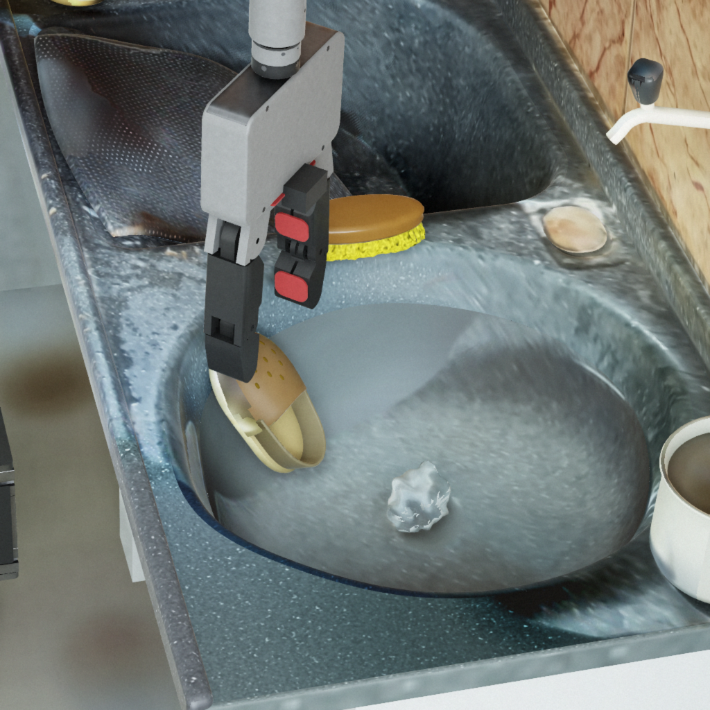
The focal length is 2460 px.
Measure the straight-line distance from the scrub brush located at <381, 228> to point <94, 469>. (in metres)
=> The scrub brush located at <381, 228> and point <94, 469> are 1.16 metres apart.
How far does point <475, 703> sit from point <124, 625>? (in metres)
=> Between point <124, 625> and point <475, 703>, the distance is 1.22 metres.
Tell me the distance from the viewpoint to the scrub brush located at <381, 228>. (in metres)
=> The scrub brush located at <381, 228> is at a depth of 2.39 metres.
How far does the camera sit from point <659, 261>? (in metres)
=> Point <659, 261> lies at roughly 2.39 metres from the camera.
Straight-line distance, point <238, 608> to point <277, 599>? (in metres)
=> From point <238, 608> to point <277, 599> it is 0.03 metres.
